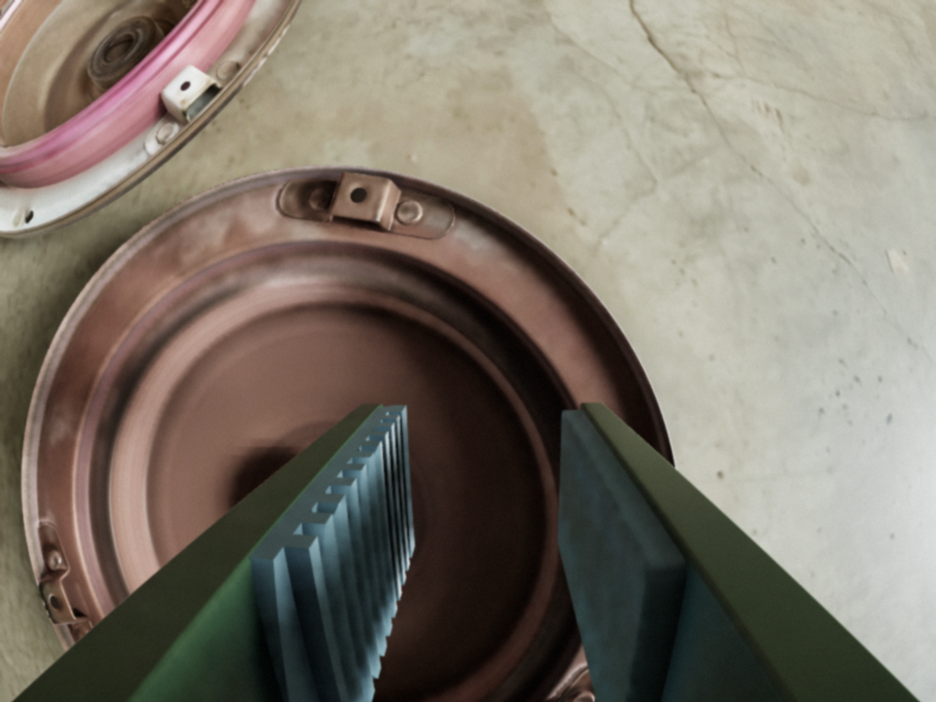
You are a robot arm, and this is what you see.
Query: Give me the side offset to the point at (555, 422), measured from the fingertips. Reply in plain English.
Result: The off-center distance of the point at (555, 422) from the gripper centerline is 0.018m to the right.
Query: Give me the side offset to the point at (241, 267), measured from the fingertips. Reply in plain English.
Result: The off-center distance of the point at (241, 267) from the gripper centerline is 0.069m to the left.
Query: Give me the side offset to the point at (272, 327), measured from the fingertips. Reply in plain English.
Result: The off-center distance of the point at (272, 327) from the gripper centerline is 0.067m to the left.
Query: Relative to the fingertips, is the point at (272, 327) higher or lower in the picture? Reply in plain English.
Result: The point at (272, 327) is higher in the picture.
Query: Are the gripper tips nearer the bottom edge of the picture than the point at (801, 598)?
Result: No.
